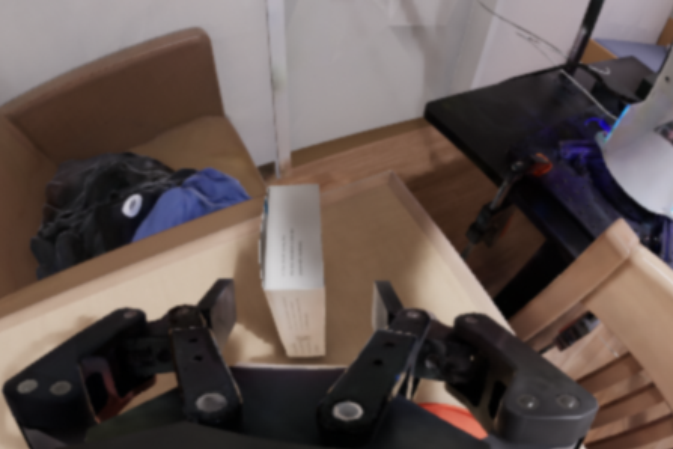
Please report the up or down distance, in the wrist camera image, between the gripper's pointing line and the white box at pixel (285, 204). No need to be exact. Answer: 4 centimetres up
Which do the jaws come closer to, the surface at (568, 338) or the surface at (652, 296)? Answer: the surface at (652, 296)
What forward advance puts the fingertips level with the white box at pixel (285, 204)? No need to be exact. Answer: about 4 centimetres
How far off are the gripper fingertips from the wooden chair at pixel (633, 306)? No need to be exact. Answer: about 28 centimetres
gap between jaw tips and the surface at (666, 293)? No need to be exact. Answer: about 28 centimetres
Estimate the left/right move needed to align the gripper with the white box at pixel (285, 204). No need to be exact. Answer: 1 centimetre left
